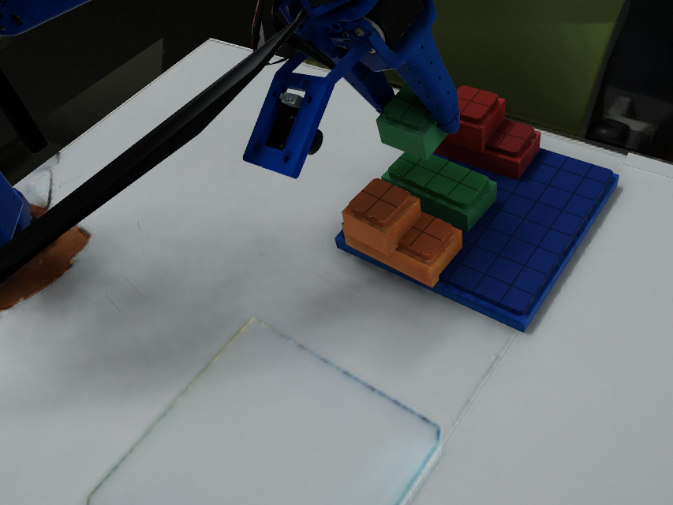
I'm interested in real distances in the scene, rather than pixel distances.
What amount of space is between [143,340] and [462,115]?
237mm

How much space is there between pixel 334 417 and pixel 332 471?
1.16 inches

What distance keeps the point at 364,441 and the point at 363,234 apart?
0.114 m

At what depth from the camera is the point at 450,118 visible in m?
0.361

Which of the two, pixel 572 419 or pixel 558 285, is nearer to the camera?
pixel 572 419

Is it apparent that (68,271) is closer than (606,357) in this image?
No

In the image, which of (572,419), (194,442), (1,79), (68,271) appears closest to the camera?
(572,419)

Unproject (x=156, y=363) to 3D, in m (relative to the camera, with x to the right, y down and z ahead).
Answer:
(-0.105, 0.065, 0.393)

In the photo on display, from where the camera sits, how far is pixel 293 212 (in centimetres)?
45.6

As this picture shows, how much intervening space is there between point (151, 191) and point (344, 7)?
243 millimetres

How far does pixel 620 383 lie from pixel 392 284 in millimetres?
135

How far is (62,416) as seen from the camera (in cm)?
38.0

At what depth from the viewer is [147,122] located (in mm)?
551

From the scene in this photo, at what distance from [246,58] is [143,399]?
0.648 ft

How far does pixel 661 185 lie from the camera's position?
420 mm

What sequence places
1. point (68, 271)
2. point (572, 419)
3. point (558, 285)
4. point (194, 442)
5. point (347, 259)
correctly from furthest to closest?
point (68, 271) → point (347, 259) → point (558, 285) → point (194, 442) → point (572, 419)

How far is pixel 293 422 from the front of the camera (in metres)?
0.355

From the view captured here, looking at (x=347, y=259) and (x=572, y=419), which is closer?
(x=572, y=419)

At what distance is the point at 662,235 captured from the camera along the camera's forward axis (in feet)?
1.297

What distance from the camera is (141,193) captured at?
494 millimetres

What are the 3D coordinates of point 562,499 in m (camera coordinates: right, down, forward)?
(0.103, 0.113, 0.308)

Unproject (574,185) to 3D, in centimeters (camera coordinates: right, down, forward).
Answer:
(14.5, -4.1, 41.2)

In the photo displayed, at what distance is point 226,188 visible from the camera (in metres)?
0.483
